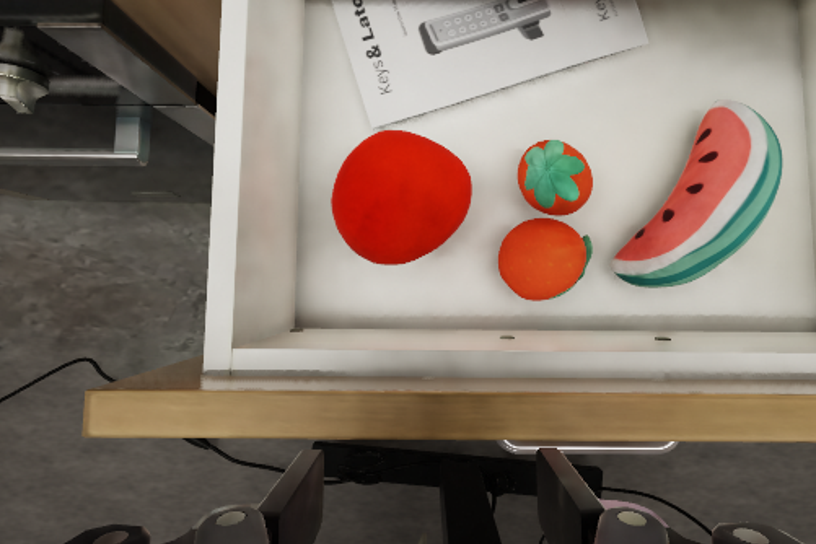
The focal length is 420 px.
**Question:** The fruit plush toy at 556,261 is to the right of the end effector, true? Write 1 for yes and 0 for no.
**Answer:** 1

**Question:** How far ahead of the fingertips is the oven knob at 23,83, measured along the gripper's pointing direction? [inches] Tell me briefly.
**Answer:** 7.4 inches more.

**Question:** how much to nudge the hand left or right for the red plush toy at 406,217
[inches] Tell me briefly.
**Answer:** About 0.5 inches to the left, I think.

**Question:** Tell me the along-axis distance from the gripper's tips to the red plush toy at 406,217. [inches] Tell me briefly.
**Answer:** Roughly 3.0 inches ahead of the tips.

**Question:** Would the tool's pointing direction hit within 2 inches of pixel 212,297? Write 1 for yes and 0 for no.
**Answer:** 0

